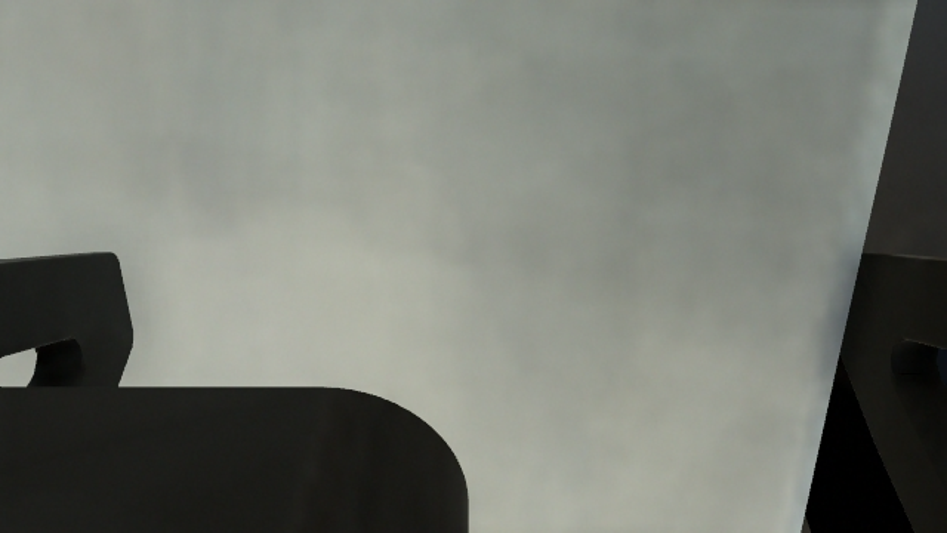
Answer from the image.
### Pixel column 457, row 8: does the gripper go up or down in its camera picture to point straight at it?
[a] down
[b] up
b

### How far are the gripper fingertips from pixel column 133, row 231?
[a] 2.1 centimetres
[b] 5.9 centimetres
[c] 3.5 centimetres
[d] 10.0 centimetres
b

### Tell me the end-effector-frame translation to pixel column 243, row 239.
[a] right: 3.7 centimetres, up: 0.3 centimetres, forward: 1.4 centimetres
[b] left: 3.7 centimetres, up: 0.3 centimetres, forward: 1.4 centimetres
b

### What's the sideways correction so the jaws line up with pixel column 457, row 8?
left: 0.4 centimetres

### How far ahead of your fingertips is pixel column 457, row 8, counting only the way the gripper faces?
0.6 centimetres

